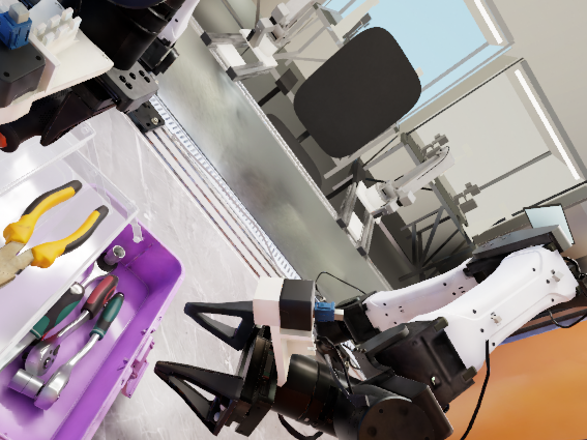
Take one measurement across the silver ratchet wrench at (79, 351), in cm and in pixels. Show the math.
Physical span ≈ 14.8 cm
Endpoints: (39, 407), (123, 293)
Span in pixels = √((123 − 39)² + (407 − 293)²) = 142 px
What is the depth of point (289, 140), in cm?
203.0
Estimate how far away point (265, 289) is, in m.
0.298
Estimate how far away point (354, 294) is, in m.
1.003
